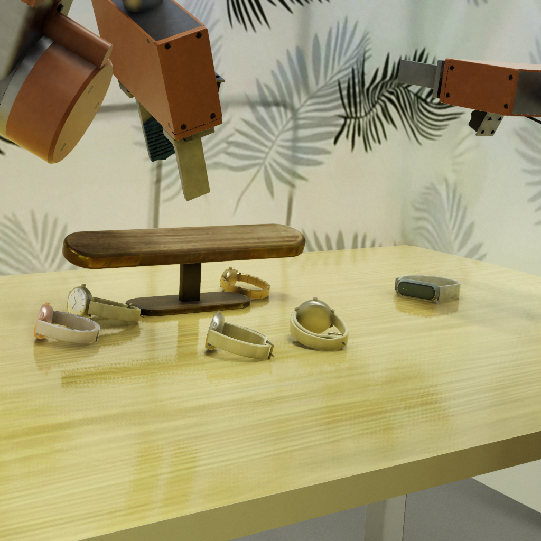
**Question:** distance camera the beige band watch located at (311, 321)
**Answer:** About 37.4 inches.

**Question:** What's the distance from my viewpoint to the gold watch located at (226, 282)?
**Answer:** Maybe 43.1 inches.

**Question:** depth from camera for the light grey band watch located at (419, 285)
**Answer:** I'd say 44.1 inches.

